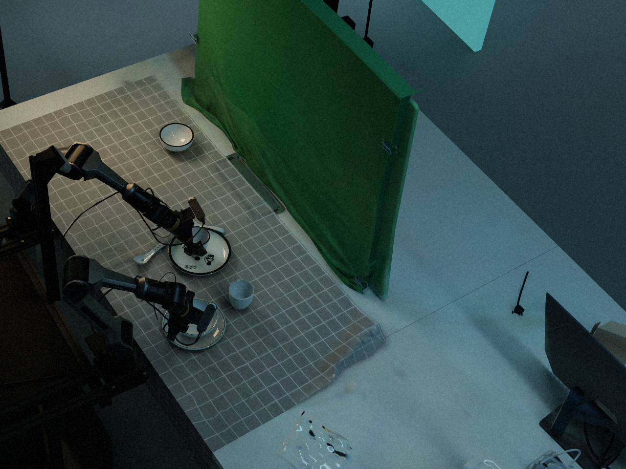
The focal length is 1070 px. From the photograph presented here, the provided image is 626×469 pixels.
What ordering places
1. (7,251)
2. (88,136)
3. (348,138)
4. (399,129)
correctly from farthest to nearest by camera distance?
1. (88,136)
2. (7,251)
3. (348,138)
4. (399,129)

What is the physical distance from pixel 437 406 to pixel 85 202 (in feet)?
4.126

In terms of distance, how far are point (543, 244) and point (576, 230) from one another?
114.5 cm

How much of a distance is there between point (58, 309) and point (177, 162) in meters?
0.657

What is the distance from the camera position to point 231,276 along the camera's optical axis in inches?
127.00

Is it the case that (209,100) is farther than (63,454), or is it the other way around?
(209,100)

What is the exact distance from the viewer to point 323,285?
324.1 cm

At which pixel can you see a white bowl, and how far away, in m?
[183,138], 3.561 m

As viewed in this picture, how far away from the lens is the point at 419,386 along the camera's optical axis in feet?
9.982

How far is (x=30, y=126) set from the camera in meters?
3.543

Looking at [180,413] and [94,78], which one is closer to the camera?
[180,413]

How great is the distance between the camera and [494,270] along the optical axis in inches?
131.97

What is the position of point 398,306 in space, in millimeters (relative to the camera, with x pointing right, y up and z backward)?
(257, -216, -3220)

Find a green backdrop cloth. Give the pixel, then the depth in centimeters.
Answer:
(265, 84), 324.5 centimeters

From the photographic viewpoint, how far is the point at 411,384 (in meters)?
3.044

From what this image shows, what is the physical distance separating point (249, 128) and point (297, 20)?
60.7 cm

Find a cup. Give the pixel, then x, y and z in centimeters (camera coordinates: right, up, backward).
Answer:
[238, 289], at (-21.9, -16.3, -315.1)

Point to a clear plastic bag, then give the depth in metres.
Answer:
(326, 447), 2.879 metres

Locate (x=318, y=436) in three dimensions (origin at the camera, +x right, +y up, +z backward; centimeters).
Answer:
(1.4, -54.6, -289.9)

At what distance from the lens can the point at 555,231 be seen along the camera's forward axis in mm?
4514

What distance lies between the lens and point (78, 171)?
9.676 ft
